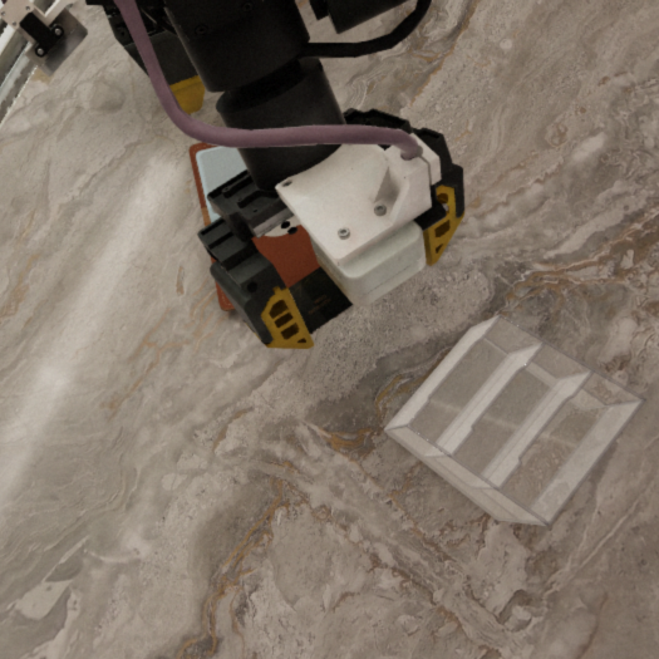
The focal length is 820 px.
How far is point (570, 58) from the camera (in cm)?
64.7
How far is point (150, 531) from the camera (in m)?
0.534
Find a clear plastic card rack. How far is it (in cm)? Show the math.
Pixel: (531, 397)
Endpoints: (458, 489), (564, 350)
Size in the image = √((564 - 458)² + (489 - 350)²) = 175 px
Actual size ≈ 10.8 cm
Distance = focal length · actual size / size in the image = 820 · 10.8 / 175 = 50.6 cm
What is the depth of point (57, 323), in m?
0.595
